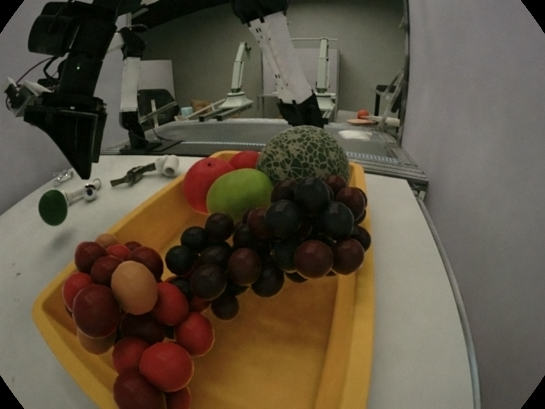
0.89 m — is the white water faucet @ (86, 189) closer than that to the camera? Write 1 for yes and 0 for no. 1
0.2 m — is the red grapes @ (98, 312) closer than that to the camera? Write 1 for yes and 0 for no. 1
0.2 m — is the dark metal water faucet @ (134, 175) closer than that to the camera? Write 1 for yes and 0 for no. 0
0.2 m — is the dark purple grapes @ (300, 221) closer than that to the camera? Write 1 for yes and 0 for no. 1
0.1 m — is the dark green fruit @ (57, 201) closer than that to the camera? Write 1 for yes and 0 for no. 0
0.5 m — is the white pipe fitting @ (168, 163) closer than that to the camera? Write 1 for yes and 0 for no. 1
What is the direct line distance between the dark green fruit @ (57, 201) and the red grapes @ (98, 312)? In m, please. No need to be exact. 0.31
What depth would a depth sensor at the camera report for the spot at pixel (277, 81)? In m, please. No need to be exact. 0.41
